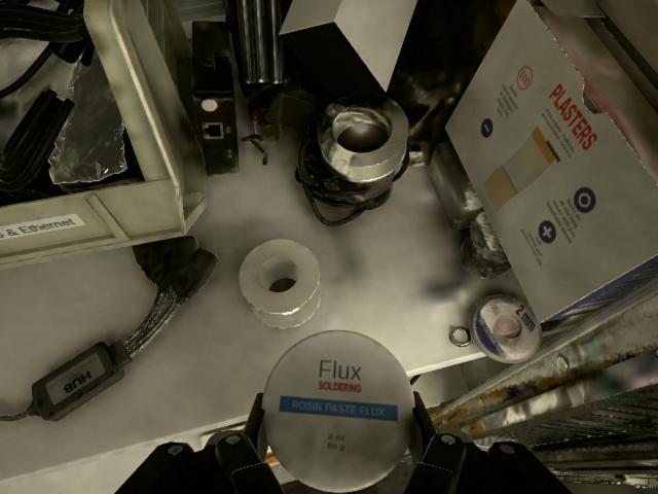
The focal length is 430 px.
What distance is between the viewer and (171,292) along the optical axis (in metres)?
0.316

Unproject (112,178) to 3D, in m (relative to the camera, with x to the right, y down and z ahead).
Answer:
(-0.138, -0.044, 0.273)

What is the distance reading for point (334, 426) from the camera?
173 mm

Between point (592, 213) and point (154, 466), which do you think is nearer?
point (154, 466)

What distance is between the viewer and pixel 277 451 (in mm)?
169

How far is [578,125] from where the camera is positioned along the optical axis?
0.205 meters

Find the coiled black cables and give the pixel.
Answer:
(50, 29)

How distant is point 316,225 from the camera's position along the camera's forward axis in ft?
1.112

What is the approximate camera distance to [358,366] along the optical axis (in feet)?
0.603

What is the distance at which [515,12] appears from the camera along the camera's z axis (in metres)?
0.235

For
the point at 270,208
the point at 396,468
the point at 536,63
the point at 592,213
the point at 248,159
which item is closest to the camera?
the point at 592,213

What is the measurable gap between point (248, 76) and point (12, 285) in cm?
23.5

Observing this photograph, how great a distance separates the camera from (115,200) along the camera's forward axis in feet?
0.854

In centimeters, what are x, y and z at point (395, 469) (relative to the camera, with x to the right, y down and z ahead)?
(22.8, 76.5, 147.2)

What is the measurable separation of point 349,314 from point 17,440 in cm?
22.7

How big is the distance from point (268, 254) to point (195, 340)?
80 mm

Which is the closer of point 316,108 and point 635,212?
point 635,212

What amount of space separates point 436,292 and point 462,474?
17.6cm

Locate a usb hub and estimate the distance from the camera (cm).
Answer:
[166,261], 30.7 cm
